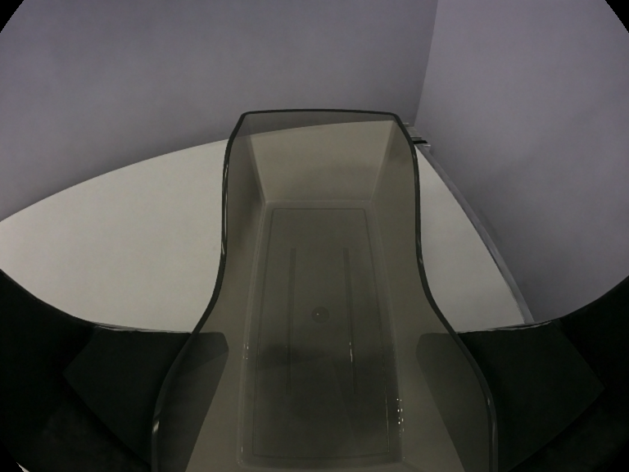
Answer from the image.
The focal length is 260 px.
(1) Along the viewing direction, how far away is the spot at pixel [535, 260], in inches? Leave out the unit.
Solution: 5.8
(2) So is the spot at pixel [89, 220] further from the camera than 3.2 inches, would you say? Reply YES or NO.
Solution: YES
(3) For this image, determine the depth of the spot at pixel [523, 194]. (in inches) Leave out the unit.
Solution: 5.9
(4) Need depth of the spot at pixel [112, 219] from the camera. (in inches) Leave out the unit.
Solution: 6.6
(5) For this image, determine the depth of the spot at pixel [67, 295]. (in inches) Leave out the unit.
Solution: 4.9
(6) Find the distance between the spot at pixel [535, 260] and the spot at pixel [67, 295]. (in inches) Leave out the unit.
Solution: 13.8
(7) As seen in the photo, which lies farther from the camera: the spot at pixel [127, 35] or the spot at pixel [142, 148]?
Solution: spot at pixel [142, 148]
